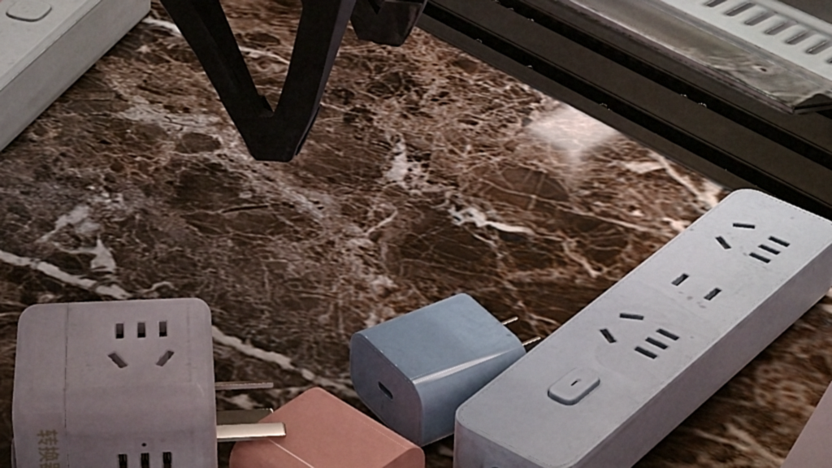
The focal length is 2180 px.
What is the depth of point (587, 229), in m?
0.802
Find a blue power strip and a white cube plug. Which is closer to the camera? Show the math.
Blue power strip: at (691, 327), depth: about 70.6 cm
White cube plug: at (153, 371), depth: about 63.1 cm
Compare the depths: 63.1 < 70.6
Closer to the camera: white cube plug
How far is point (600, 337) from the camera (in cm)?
70.1
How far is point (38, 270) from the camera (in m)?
0.771
